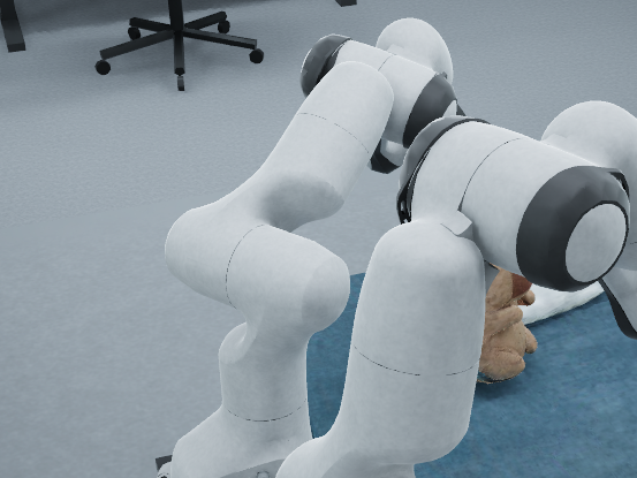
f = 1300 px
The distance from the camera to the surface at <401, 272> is 1.04 m.
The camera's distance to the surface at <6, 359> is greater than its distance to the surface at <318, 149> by 1.76 m.
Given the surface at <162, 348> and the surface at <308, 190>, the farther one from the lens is the surface at <162, 348>.
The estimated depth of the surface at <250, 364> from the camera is 1.60 m.
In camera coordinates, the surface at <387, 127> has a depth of 1.71 m.
